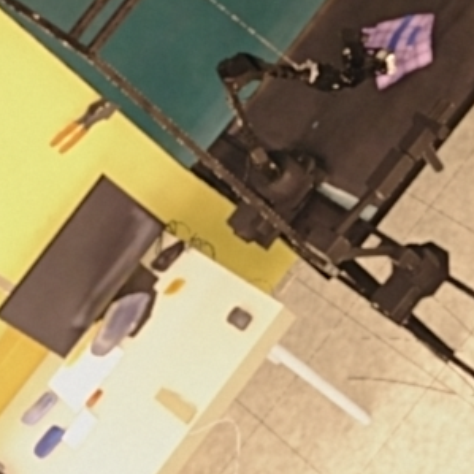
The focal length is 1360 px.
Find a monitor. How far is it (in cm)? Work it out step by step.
Pixel: (107, 227)
Opposite edges: (39, 344), (145, 206)
Size in pixels = sqrt((145 - 39)**2 + (344 - 206)**2) = 174 px
Real size ~ 49.8 cm
Distance from the camera = focal length * real size / size in pixels = 1360 * 49.8 / 174 = 389.2 cm
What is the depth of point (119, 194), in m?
3.835
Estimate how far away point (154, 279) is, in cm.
399.3
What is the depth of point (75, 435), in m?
3.876
